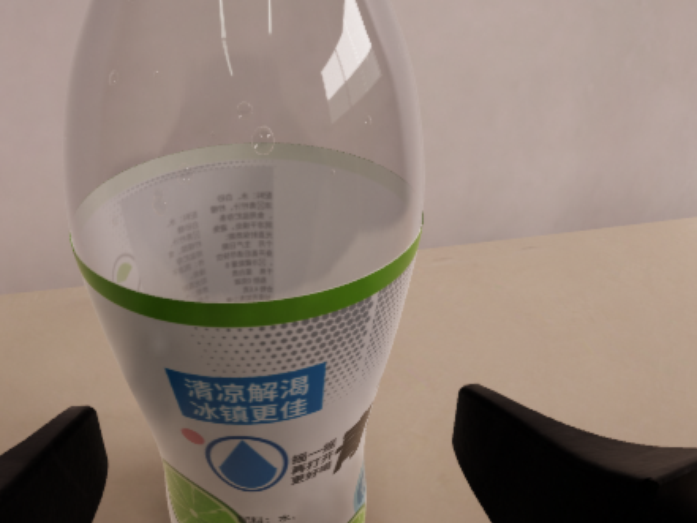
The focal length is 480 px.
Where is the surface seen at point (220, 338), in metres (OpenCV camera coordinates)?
(-0.018, 0.011, 0.066)

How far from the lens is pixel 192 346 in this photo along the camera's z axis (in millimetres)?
67

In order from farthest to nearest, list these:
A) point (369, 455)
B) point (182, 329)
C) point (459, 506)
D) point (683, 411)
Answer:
1. point (683, 411)
2. point (369, 455)
3. point (459, 506)
4. point (182, 329)

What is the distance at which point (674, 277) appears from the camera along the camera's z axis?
1.115 feet

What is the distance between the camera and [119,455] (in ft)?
0.600

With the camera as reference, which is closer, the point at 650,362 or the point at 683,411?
the point at 683,411

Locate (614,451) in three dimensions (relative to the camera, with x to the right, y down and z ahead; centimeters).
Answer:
(5.1, 3.6, 7.8)

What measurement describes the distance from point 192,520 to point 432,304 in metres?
0.210

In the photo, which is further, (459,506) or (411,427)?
(411,427)

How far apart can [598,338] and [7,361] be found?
1.155 feet

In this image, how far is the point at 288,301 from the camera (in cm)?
6.4

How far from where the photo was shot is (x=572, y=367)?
0.251 m

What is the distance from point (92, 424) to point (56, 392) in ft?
0.448

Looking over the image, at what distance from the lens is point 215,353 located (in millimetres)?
67

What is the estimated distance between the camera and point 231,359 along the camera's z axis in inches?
2.70

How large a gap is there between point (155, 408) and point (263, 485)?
0.030 m

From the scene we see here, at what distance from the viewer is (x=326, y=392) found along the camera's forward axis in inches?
3.17
